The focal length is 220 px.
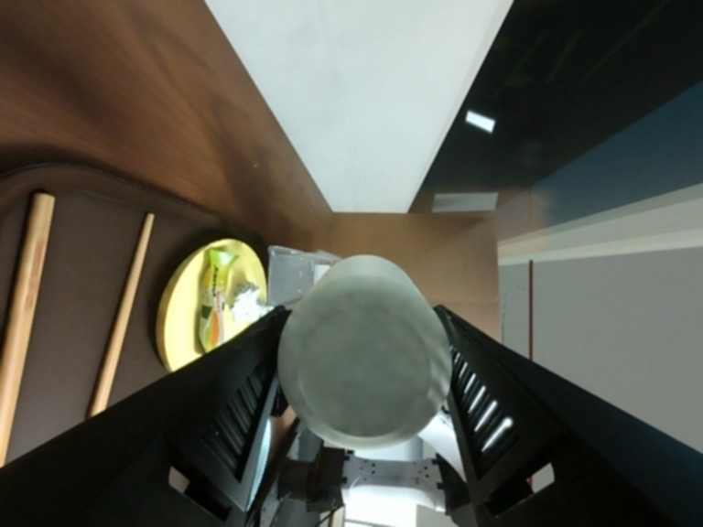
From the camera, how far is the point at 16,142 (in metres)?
0.128

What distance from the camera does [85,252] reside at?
158 millimetres

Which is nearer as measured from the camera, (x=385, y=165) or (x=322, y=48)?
(x=322, y=48)

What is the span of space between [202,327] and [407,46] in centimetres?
45.6

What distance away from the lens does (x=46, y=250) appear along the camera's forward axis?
13.9cm

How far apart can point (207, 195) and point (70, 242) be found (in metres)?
0.145

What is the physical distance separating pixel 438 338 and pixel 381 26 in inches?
15.42

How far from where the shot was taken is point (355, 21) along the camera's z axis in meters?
0.275

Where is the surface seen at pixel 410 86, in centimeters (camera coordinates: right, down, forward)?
(9.9, -29.8, 36.3)

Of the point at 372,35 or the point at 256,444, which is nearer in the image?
the point at 256,444

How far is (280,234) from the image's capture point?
0.491m

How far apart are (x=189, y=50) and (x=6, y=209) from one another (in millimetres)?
240

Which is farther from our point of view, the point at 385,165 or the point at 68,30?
the point at 385,165

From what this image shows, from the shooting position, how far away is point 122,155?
182 mm

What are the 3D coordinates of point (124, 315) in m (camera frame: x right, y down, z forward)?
(-0.187, 0.043, 0.178)

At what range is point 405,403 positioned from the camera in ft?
0.216

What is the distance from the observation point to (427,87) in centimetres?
36.4
